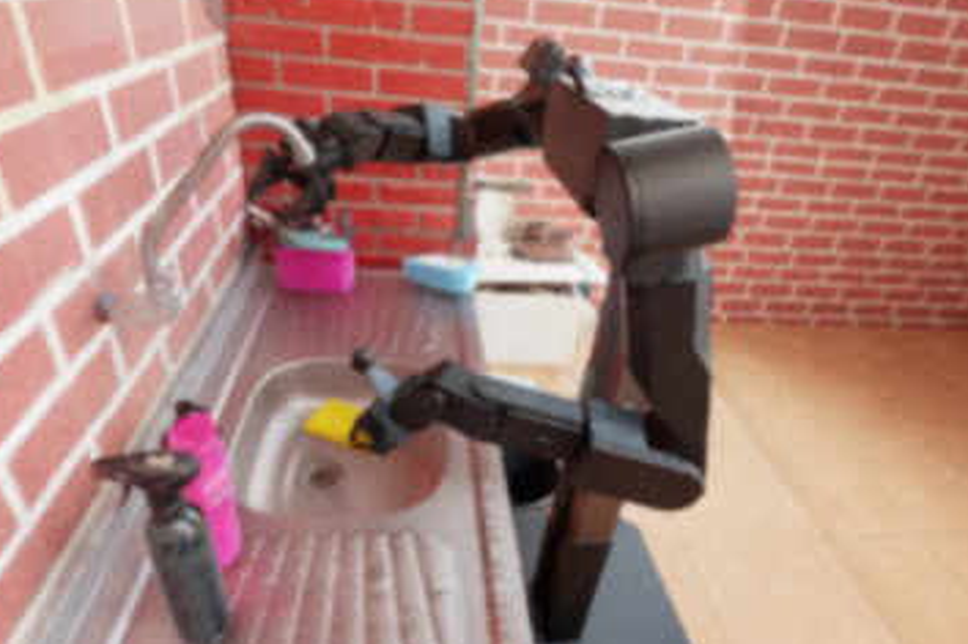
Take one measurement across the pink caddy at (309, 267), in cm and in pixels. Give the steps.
Real size ≈ 16.7 cm
Opposite edges: (276, 267), (353, 267)
Size in the image = 353 − 276 = 77 px
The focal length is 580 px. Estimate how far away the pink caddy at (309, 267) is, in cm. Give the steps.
Distance from the camera = focal length × real size ÷ size in the image = 580 × 16.7 ÷ 77 = 125.8 cm
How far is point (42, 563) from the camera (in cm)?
60.7
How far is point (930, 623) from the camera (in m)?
1.734
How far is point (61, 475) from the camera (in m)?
0.637
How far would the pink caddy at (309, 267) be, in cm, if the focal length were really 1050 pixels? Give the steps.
Distance from the camera = focal length × real size ÷ size in the image = 1050 × 16.7 ÷ 77 = 227.7 cm
